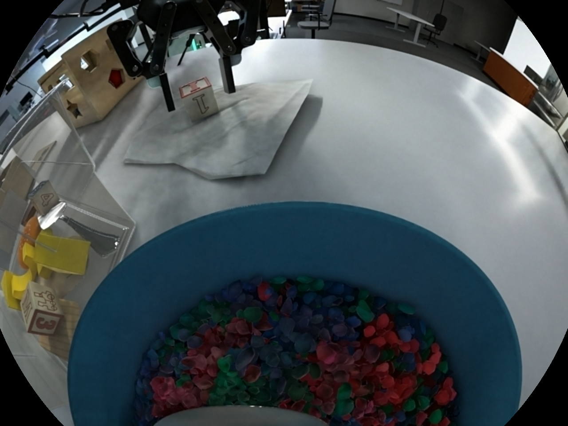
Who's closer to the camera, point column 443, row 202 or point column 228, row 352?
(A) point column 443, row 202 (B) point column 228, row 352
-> (B)
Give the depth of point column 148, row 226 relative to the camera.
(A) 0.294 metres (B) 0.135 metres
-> (B)
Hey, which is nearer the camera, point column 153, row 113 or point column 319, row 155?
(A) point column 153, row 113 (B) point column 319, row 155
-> (B)
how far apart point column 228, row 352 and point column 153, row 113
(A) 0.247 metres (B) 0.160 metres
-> (A)
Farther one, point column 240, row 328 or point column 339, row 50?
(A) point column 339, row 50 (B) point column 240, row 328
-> (A)
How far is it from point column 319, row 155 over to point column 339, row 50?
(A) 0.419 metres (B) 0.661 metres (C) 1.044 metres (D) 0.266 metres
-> (D)
